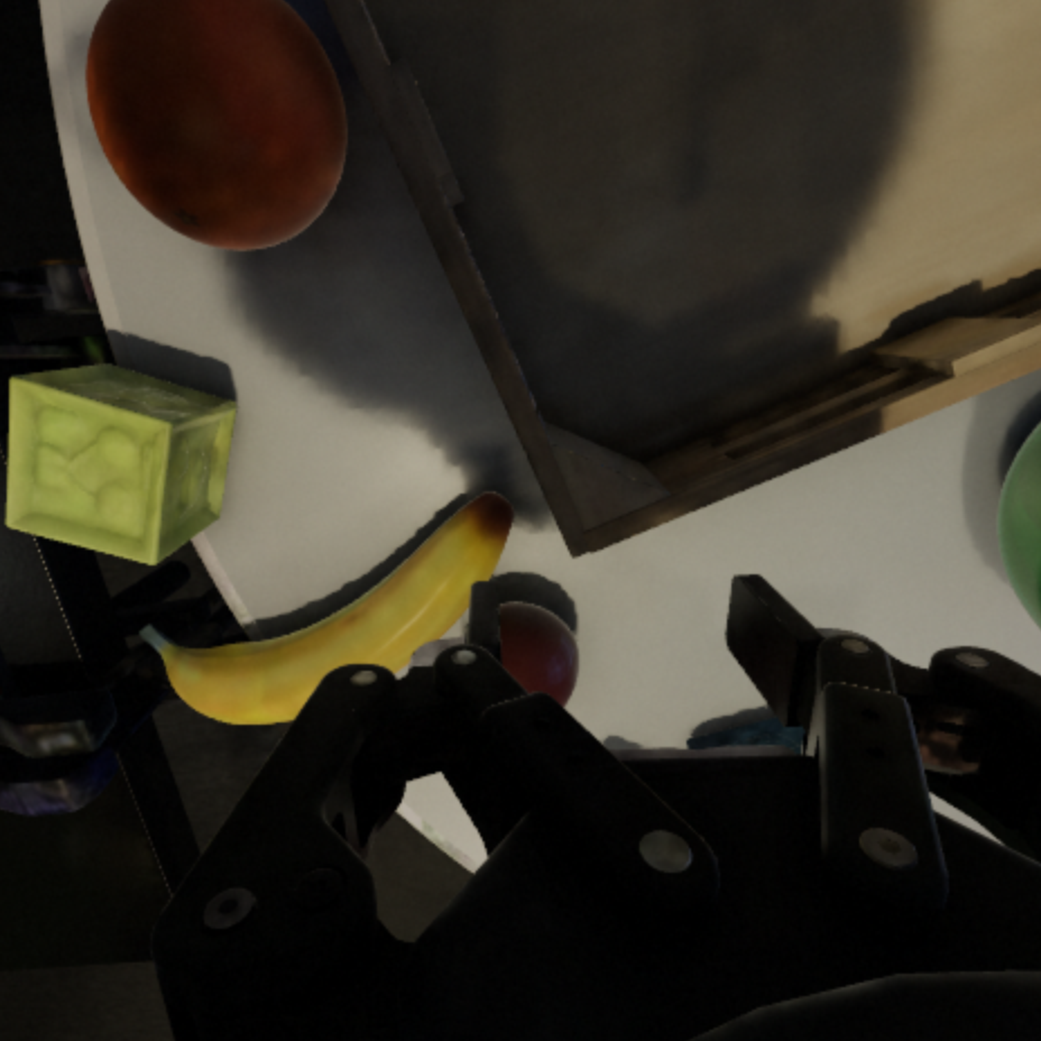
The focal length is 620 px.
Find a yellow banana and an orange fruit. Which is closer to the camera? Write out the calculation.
Yellow banana: at (216, 674), depth ~ 26.6 cm
Orange fruit: at (232, 169), depth ~ 17.1 cm
Compare the depths: 17.1 < 26.6
Closer: orange fruit
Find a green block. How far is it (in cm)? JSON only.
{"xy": [151, 440], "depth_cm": 21.1}
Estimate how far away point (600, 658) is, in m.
0.294
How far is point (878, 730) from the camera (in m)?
0.090
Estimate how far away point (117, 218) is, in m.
0.236
